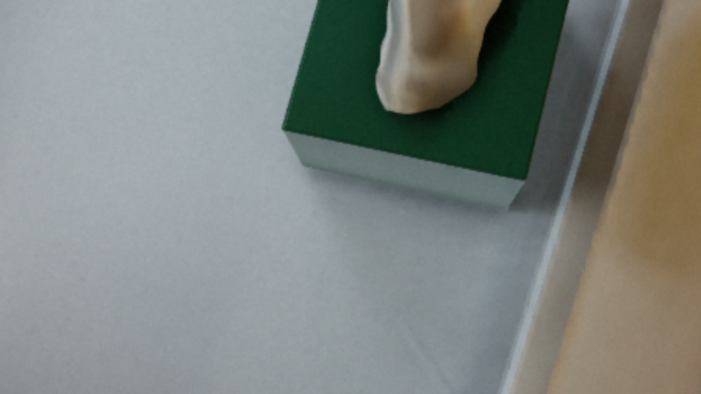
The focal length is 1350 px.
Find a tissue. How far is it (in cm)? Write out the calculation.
Pixel: (445, 66)
Endpoints: (386, 17), (481, 44)
Span in the image = √((481 − 386)² + (44 − 17)²) = 99 px
Actual span ≈ 4.3 cm
Distance = focal length × actual span / span in the image = 1350 × 4.3 / 99 = 58.6 cm
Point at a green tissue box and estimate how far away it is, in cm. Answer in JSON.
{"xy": [498, 154], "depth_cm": 57.1}
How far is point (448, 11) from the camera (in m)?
0.559
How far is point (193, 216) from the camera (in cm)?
69.3
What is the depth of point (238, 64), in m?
0.710
